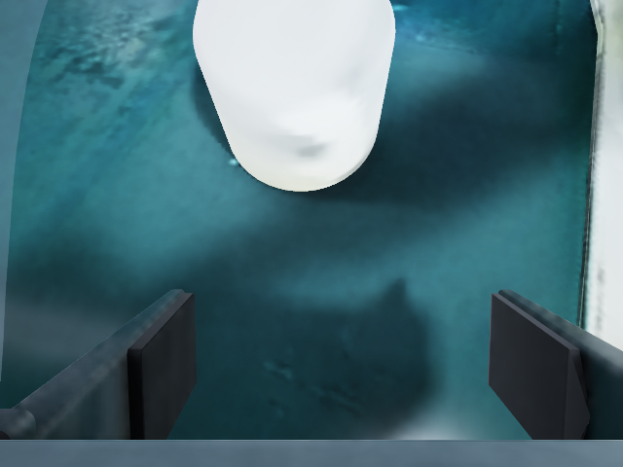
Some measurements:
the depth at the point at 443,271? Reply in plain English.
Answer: About 25.6 centimeters from the camera.
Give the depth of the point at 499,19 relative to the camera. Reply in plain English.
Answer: Its depth is about 29.3 centimeters.
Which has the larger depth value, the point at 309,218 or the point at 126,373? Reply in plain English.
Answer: The point at 309,218, it's more distant.
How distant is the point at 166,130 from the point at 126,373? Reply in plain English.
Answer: I'd say 18.4 centimeters.
